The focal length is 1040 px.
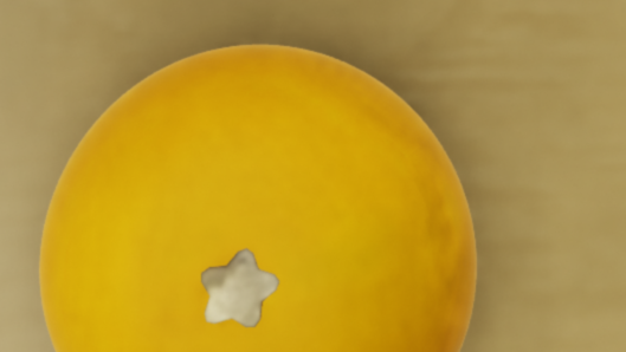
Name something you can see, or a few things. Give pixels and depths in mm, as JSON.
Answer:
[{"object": "orange fruit", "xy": [307, 246], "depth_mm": 155}]

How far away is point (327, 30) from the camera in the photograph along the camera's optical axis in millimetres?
217

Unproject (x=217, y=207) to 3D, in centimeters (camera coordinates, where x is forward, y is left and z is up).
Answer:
(15.6, 1.4, -0.5)

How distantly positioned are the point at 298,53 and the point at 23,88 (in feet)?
0.23

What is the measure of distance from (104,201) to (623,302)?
116 mm

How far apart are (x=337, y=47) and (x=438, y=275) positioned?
0.07 meters

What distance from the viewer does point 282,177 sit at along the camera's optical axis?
6.12 inches

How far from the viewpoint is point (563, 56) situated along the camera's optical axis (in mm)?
219

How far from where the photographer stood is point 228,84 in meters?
0.16

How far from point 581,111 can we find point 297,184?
0.09 meters

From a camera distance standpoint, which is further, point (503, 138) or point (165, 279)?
point (503, 138)

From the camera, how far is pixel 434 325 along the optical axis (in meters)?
0.16

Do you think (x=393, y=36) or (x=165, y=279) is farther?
(x=393, y=36)

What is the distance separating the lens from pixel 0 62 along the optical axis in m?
0.21

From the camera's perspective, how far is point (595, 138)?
0.22 metres

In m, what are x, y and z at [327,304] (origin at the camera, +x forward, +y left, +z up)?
(0.155, -0.002, -0.019)

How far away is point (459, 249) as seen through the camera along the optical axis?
16.8 centimetres

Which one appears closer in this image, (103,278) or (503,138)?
(103,278)
